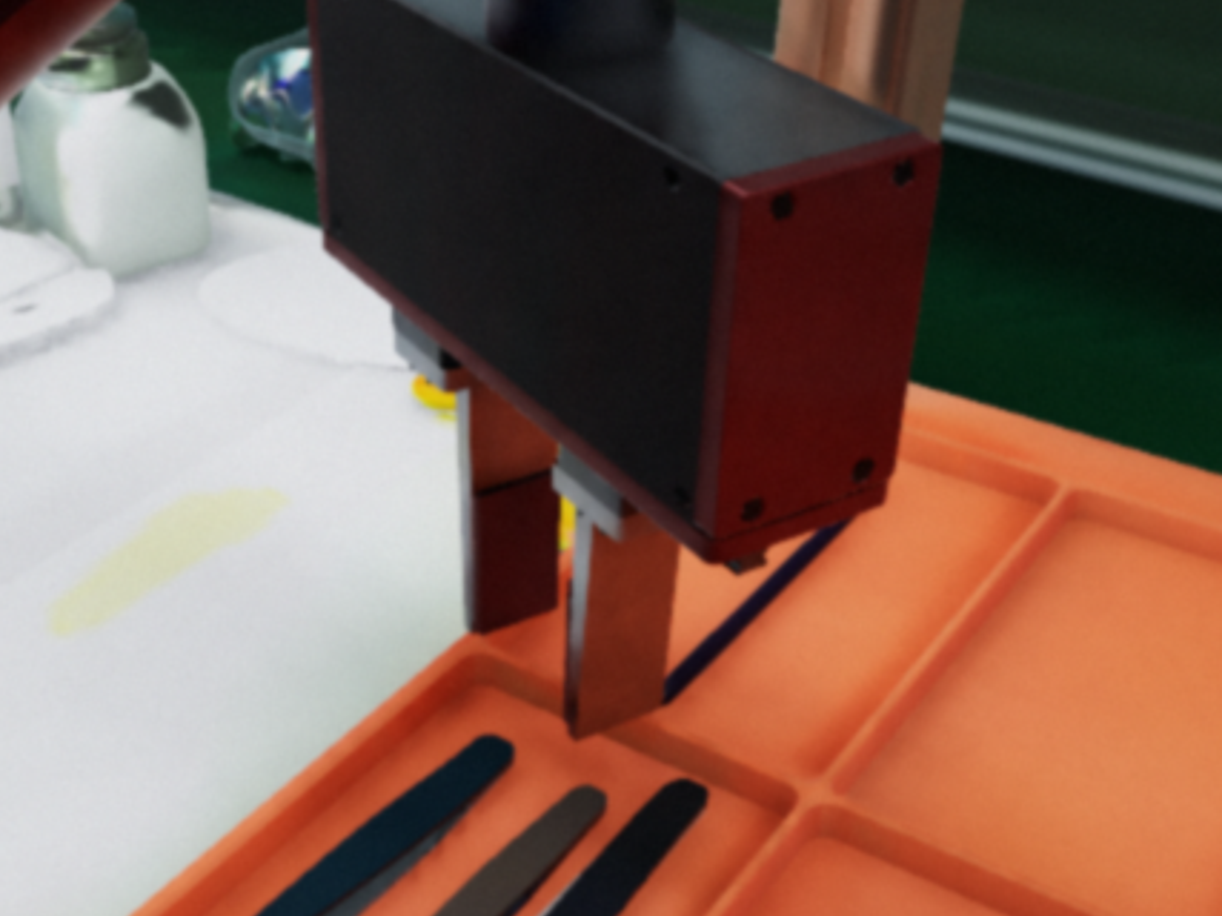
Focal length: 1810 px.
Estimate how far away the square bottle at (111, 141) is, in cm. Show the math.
True size ≈ 7.7 cm
Edge pixels: (17, 155), (203, 129)
Apparent size = √((203 − 17)² + (155 − 129)²) = 188 px
Depth = focal length × true size ÷ apparent size = 1810 × 7.7 ÷ 188 = 74.1 cm
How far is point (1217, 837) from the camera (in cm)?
43.2
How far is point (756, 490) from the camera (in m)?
0.33
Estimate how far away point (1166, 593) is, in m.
0.51
